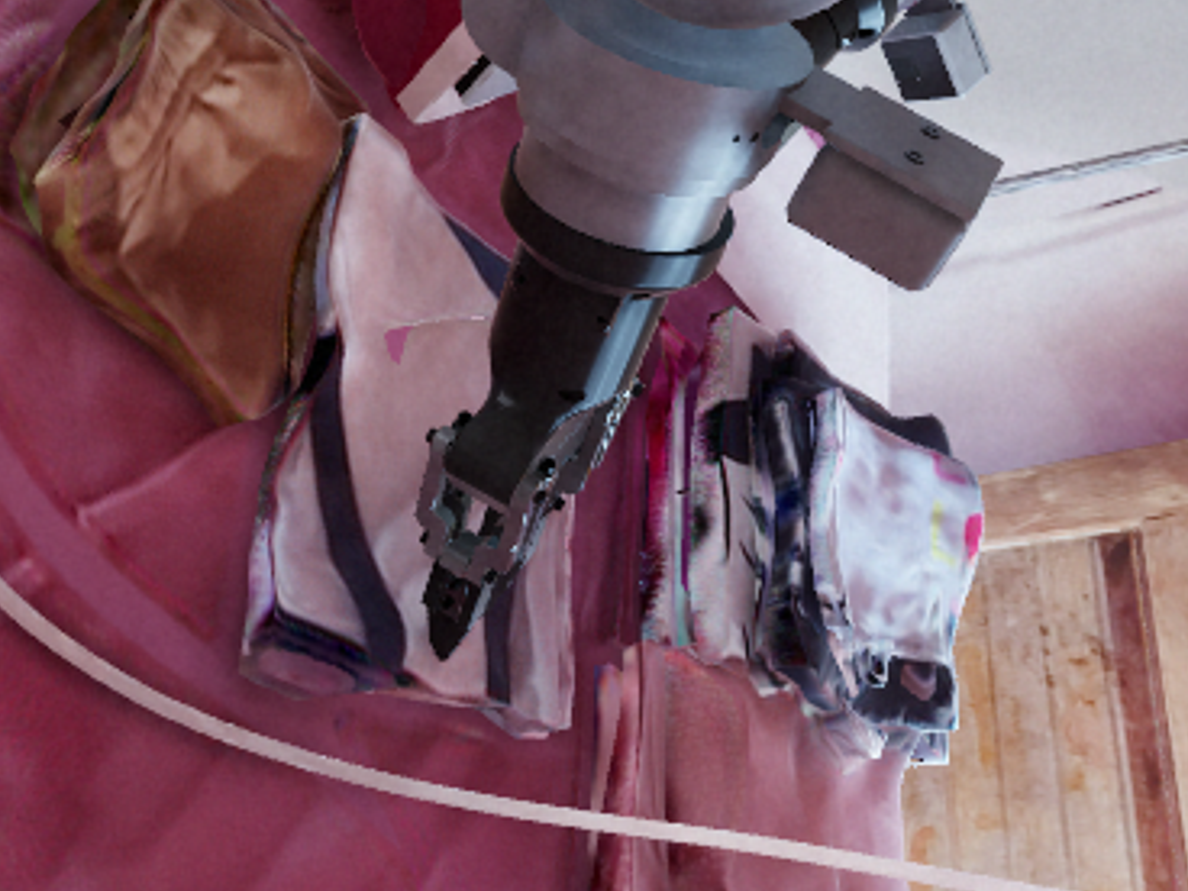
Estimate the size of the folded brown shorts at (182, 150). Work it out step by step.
Physical size ≈ 12.4 cm
Endpoints: (64, 40), (315, 275)
Size in pixels = √((315 - 64)² + (275 - 40)²) = 344 px
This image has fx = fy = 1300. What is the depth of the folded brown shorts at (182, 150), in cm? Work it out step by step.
Distance from the camera = focal length × physical size / size in pixels = 1300 × 12.4 / 344 = 46.9 cm
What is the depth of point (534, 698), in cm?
54.9
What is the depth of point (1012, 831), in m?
1.484
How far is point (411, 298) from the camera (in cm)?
55.3
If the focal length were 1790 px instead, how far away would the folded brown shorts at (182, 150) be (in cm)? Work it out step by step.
Distance from the camera = focal length × physical size / size in pixels = 1790 × 12.4 / 344 = 64.5 cm
